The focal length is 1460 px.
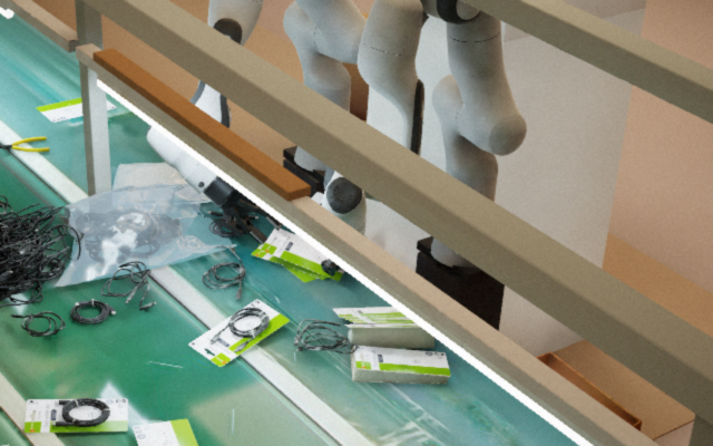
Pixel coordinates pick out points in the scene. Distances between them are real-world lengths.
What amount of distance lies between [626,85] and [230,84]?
7.804ft

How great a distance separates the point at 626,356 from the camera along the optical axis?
1.241 m

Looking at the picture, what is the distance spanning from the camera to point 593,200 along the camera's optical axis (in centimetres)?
399.6

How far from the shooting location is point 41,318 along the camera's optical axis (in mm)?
2888

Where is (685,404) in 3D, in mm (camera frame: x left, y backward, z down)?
(-271, -1198, 149)

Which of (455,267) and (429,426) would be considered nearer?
(429,426)

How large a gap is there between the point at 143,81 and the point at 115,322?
481 mm

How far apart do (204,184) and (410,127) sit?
50.1 cm

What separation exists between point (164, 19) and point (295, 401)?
1087mm

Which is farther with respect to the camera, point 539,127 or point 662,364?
point 539,127

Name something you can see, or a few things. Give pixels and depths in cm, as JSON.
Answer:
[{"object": "coiled cable", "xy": [318, 321], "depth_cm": 284.4}, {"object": "carded cable", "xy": [264, 323], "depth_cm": 284.9}]

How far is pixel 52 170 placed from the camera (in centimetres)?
342.3

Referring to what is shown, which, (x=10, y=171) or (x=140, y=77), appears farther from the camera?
(x=10, y=171)

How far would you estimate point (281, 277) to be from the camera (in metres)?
3.068

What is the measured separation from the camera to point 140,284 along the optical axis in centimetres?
294.1

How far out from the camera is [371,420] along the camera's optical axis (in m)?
2.650

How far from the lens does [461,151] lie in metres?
3.048

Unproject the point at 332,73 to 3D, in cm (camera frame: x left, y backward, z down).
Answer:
(5.6, -339.5, -34.9)
